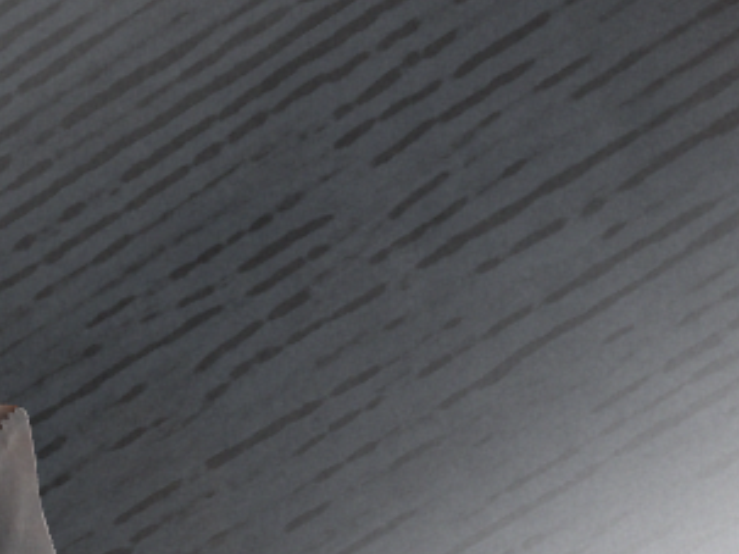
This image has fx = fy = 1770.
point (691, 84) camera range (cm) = 27
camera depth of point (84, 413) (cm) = 29
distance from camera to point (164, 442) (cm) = 29
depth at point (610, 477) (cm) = 29
